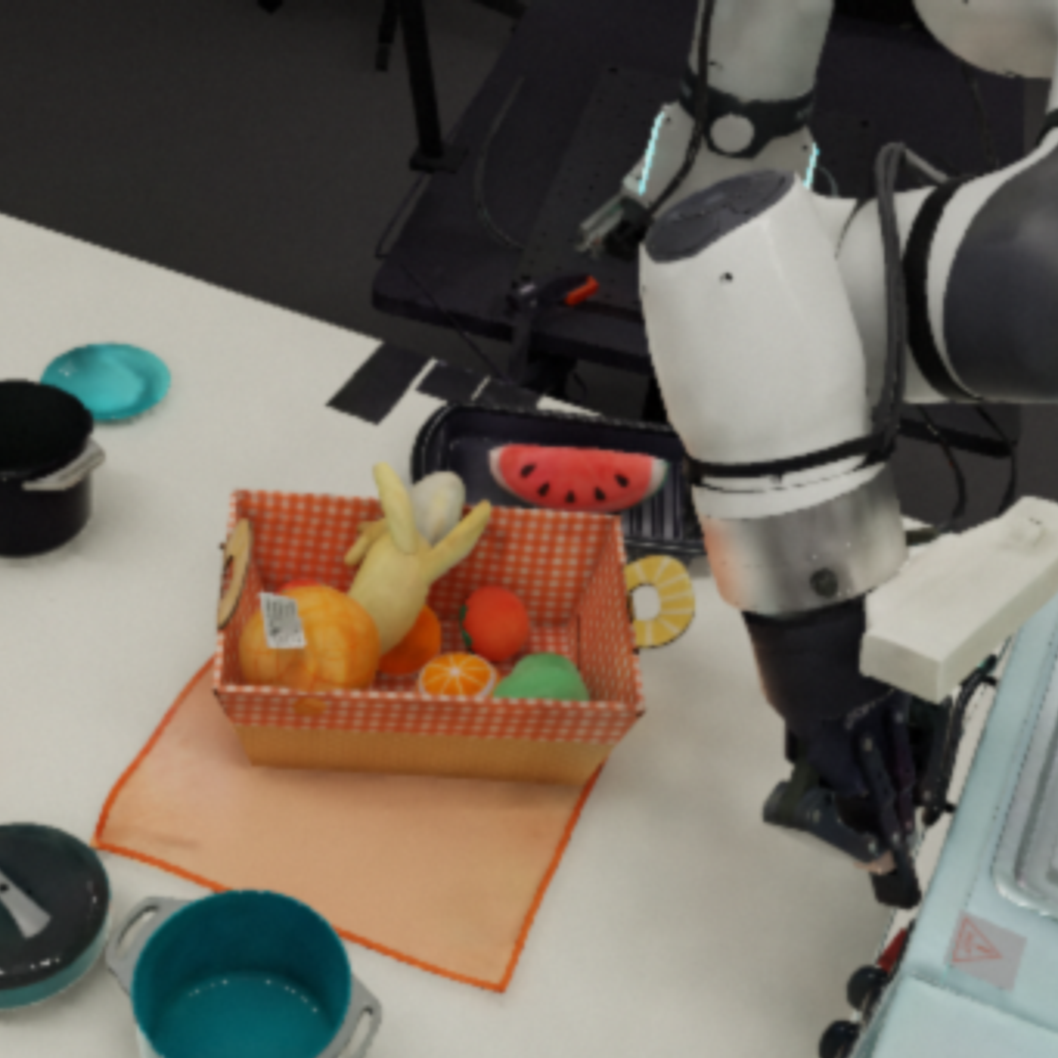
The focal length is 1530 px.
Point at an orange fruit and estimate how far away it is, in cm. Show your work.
Pixel: (308, 659)
Opposite edges: (239, 637), (377, 637)
Span in pixels = 377 - 239 = 138 px
Physical span: about 8.4 cm
Distance from the camera = focal length * physical span / span in pixels = 1530 * 8.4 / 138 = 93.1 cm
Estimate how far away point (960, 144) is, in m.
1.667
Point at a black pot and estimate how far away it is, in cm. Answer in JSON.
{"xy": [29, 488], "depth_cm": 105.3}
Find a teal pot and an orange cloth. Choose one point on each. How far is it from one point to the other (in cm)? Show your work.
Teal pot: pixel (203, 985), depth: about 87.5 cm
Orange cloth: pixel (218, 823), depth: about 95.8 cm
Offset in the image plane: about 8.0 cm
Depth offset = 95.8 - 87.5 = 8.3 cm
Total distance = sqrt(offset in the image plane^2 + depth offset^2) = sqrt(8.0^2 + 8.3^2) = 11.5 cm
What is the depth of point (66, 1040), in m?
0.848
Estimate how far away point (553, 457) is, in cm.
116.3
